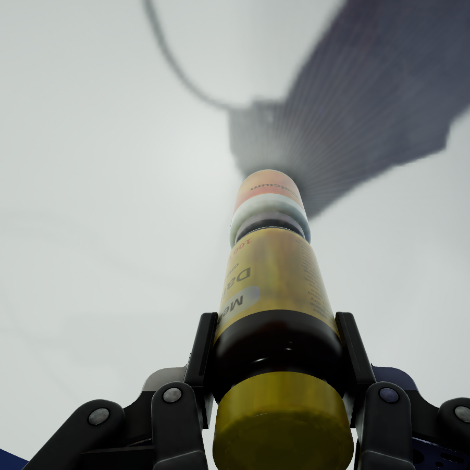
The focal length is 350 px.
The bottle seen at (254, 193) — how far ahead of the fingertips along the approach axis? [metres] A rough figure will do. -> 0.10 m ahead.
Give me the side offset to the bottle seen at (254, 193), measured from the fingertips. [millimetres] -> From here, 12 mm left.
